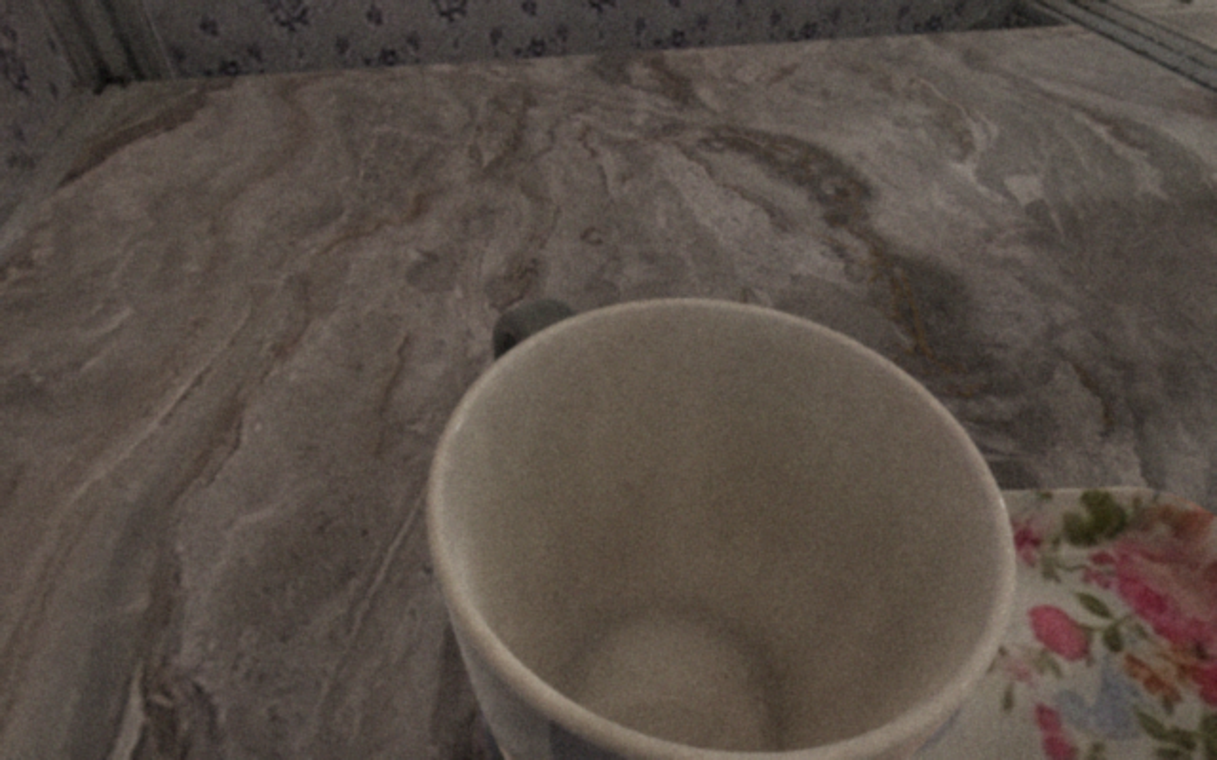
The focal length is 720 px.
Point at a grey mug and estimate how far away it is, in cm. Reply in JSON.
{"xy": [801, 603], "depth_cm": 15.9}
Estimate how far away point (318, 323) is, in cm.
29.1
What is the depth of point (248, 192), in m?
0.364
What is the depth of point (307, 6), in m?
0.522
